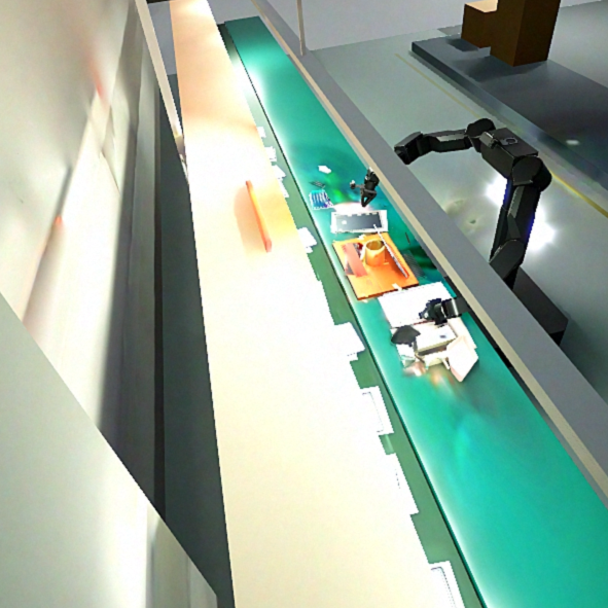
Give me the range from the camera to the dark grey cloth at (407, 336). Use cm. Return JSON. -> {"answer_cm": 195}
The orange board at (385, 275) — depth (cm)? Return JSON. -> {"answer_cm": 223}
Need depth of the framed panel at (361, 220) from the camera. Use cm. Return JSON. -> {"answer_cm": 259}
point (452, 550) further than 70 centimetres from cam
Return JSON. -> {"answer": true}
